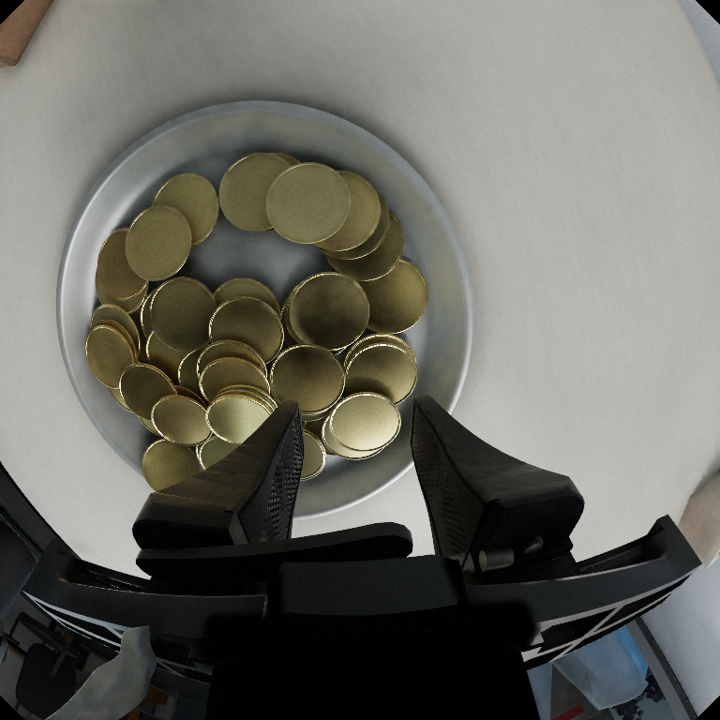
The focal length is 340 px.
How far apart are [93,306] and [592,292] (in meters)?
0.26

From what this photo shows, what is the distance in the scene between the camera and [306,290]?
13.6 cm

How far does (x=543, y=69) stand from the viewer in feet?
0.36

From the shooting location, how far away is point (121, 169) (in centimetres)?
10.2

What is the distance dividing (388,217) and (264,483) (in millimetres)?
108

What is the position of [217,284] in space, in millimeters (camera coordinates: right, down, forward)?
(-63, -33, 138)

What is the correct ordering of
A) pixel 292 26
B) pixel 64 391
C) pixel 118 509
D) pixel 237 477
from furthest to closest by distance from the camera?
1. pixel 118 509
2. pixel 64 391
3. pixel 292 26
4. pixel 237 477

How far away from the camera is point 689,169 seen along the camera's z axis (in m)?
0.12

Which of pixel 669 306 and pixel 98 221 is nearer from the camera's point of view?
pixel 98 221

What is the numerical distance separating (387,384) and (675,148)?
24.6 centimetres

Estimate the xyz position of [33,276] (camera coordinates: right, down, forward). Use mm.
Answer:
(-188, -48, 126)

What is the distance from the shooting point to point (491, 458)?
2.95 inches

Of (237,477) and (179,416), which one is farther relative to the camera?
(179,416)

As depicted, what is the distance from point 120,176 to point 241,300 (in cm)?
8.1

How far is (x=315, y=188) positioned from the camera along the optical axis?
121mm

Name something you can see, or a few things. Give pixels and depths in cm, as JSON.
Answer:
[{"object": "gold coin", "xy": [322, 212], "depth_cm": 12.3}]

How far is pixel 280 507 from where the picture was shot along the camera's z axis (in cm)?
8.7

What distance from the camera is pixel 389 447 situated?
0.17 meters
